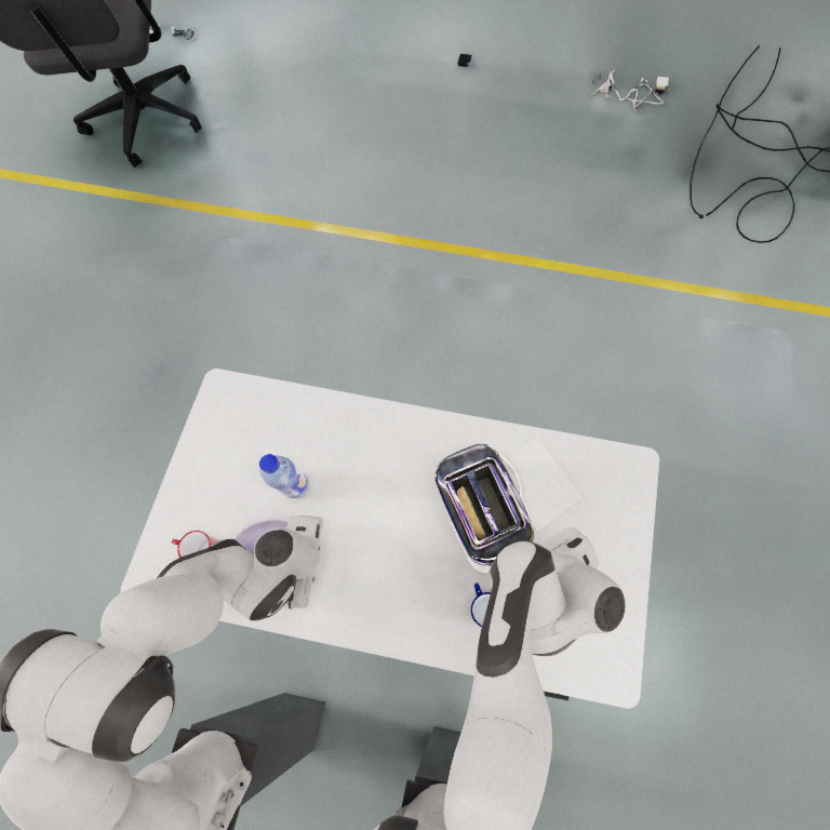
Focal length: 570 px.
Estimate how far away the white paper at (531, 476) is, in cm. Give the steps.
True size ~ 18.9 cm
Edge pixels: (514, 453), (559, 514)
Size in the image = sqrt((559 - 514)**2 + (514 - 453)**2) = 76 px
Distance = focal length * true size / size in the image = 570 * 18.9 / 76 = 141.8 cm
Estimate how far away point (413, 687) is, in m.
1.86
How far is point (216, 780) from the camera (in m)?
1.10
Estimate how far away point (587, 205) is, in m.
2.55
